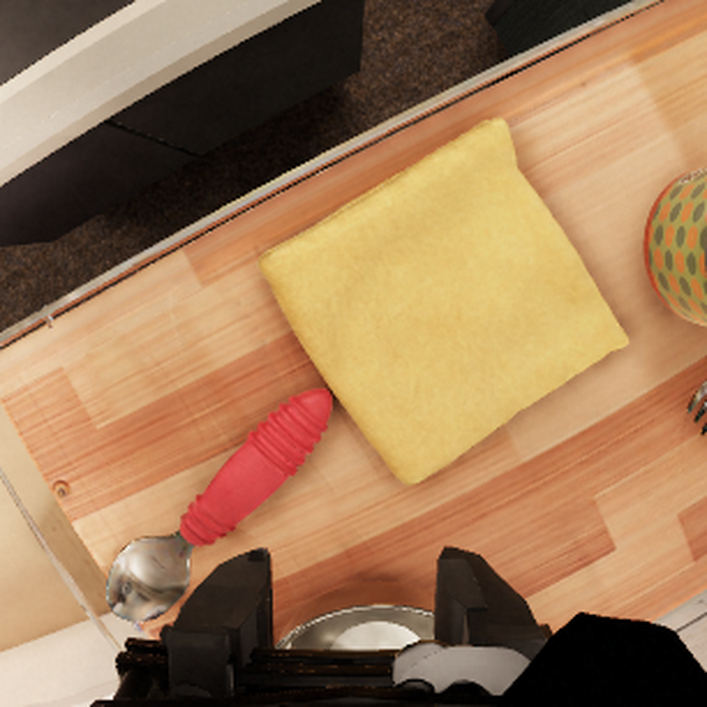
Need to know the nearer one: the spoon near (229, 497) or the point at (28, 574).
Should be the spoon near (229, 497).

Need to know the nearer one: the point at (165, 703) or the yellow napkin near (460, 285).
Should be the point at (165, 703).

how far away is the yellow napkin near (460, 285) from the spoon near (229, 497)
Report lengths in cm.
About 11.6 centimeters apart.

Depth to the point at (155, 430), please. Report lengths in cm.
Roughly 26.6 centimeters.

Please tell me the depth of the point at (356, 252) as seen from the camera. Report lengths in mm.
Depth: 238 millimeters.

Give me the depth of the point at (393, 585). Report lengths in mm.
269 millimeters.

